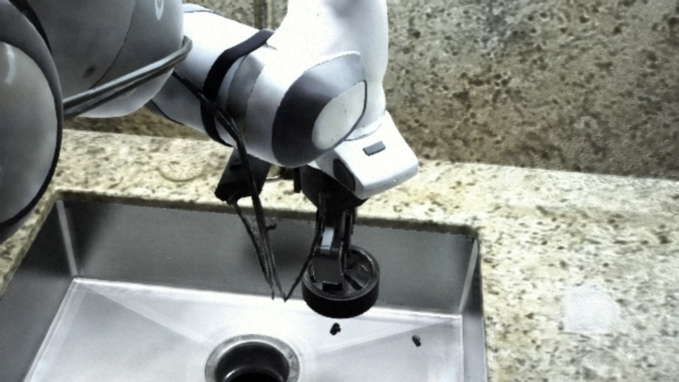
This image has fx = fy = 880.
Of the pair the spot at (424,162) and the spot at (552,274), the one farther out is the spot at (424,162).
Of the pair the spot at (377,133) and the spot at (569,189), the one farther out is the spot at (569,189).
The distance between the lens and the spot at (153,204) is 1078 mm.
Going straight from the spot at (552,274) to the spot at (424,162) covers 241 mm.
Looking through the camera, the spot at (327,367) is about 1079 mm away.
